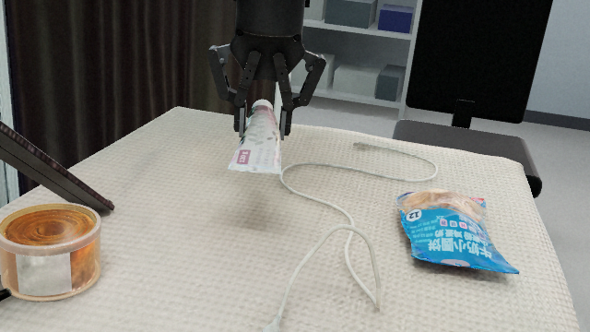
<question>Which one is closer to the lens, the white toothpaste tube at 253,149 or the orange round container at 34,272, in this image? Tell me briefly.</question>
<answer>Should be the orange round container.</answer>
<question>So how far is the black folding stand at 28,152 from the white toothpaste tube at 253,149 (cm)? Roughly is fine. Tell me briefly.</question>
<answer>Best guess: 22 cm.</answer>
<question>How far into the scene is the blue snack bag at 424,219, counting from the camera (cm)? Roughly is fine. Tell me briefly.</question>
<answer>68 cm, roughly.</answer>
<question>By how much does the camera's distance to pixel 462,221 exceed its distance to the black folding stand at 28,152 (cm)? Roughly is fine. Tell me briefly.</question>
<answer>15 cm behind.</answer>
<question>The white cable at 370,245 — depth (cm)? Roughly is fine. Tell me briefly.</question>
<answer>52 cm or so.</answer>
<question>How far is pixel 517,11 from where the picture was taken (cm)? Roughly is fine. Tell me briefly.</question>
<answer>188 cm.</answer>
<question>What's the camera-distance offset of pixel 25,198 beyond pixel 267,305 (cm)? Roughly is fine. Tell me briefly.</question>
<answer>The gap is 15 cm.</answer>
